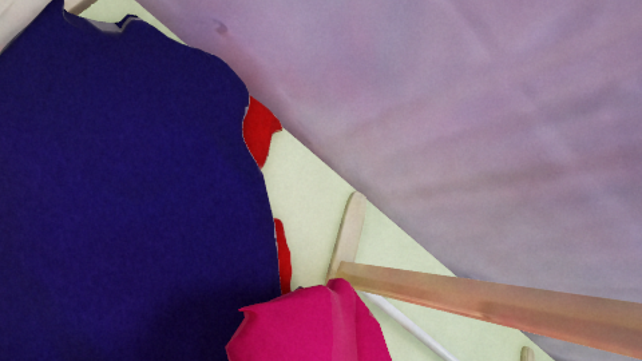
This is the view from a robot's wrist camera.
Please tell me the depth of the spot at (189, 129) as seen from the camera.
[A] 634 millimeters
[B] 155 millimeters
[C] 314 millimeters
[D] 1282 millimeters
[C]
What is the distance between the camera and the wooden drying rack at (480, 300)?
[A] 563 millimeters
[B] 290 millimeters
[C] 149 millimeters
[B]
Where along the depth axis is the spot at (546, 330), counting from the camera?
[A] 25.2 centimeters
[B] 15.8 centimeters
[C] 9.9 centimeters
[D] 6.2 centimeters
[A]
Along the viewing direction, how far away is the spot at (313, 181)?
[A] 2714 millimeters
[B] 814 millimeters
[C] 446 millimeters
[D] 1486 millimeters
[C]
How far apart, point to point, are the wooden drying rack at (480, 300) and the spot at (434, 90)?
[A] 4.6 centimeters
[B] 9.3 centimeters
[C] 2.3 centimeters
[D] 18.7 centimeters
[D]
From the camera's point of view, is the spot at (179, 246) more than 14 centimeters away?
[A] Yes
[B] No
[A]
